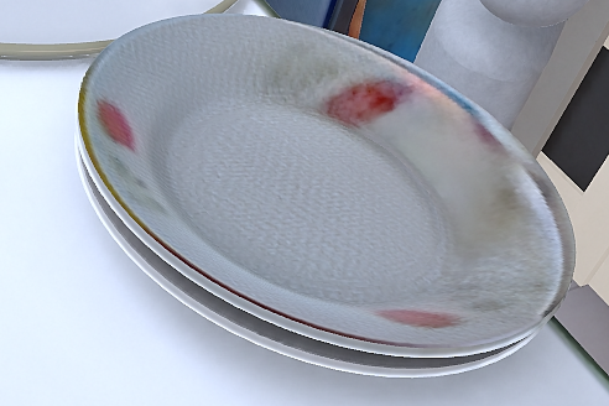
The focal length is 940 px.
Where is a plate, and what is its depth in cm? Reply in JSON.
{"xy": [363, 154], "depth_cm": 41.5}
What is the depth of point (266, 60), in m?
0.436
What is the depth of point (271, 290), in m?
0.310
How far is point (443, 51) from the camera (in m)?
0.838
